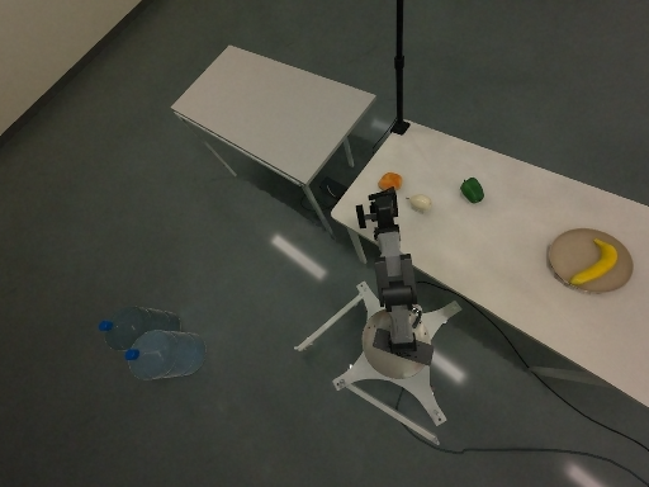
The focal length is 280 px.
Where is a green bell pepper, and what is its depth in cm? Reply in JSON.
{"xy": [473, 190], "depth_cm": 105.0}
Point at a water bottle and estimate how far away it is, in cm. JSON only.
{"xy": [189, 353], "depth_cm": 178.6}
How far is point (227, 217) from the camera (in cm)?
232.6
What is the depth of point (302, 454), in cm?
158.6
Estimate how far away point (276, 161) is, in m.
1.420
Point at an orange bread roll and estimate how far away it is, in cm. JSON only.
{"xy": [388, 176], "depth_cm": 118.1}
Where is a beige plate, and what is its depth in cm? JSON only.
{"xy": [576, 241], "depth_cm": 95.5}
